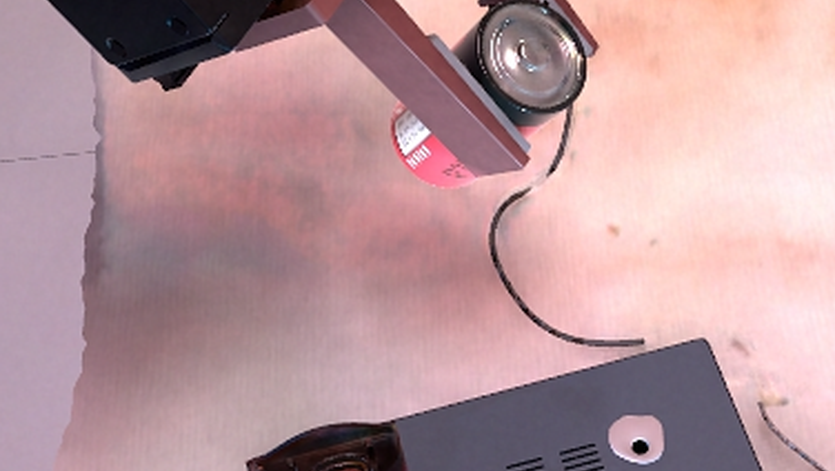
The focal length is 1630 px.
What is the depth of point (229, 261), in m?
0.50
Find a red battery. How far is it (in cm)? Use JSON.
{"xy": [531, 65], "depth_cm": 40.7}
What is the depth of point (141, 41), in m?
0.36
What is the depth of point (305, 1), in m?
0.36
